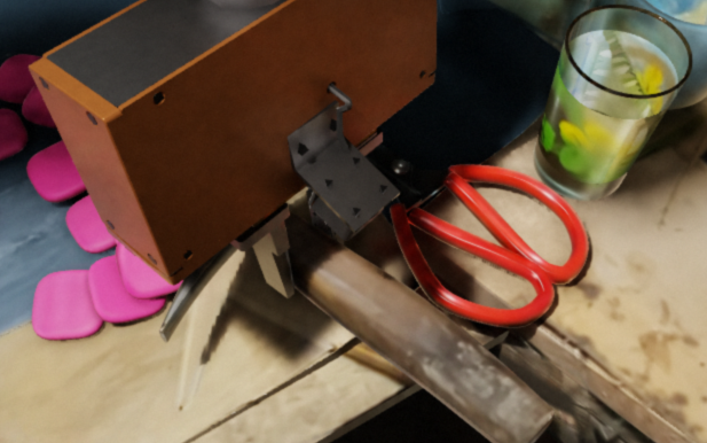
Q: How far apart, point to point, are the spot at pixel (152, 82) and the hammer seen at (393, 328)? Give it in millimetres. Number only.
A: 163
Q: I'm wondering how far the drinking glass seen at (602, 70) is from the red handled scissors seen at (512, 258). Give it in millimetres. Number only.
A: 126
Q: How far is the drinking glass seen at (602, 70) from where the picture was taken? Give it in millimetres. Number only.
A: 451
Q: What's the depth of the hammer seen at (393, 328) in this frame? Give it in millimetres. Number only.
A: 350
